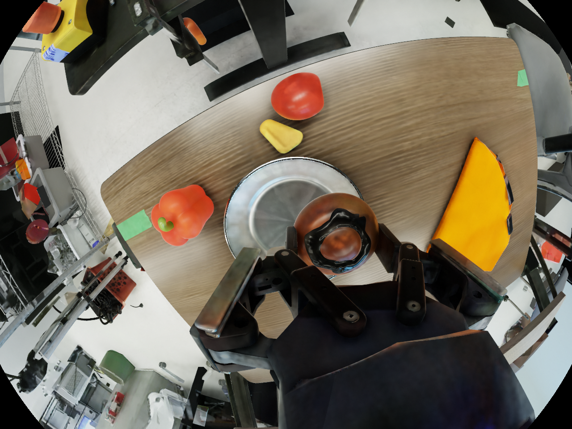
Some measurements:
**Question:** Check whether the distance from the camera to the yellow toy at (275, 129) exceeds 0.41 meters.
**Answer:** No.

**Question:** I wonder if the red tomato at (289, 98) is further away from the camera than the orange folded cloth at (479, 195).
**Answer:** No.

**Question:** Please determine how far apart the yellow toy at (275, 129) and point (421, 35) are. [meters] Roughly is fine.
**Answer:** ~1.08 meters.

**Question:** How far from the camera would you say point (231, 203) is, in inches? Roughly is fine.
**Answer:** ~8 inches.

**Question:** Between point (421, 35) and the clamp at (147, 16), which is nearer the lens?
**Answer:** The clamp at (147, 16).

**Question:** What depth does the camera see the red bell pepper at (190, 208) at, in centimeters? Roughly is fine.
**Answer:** ~17 centimeters.

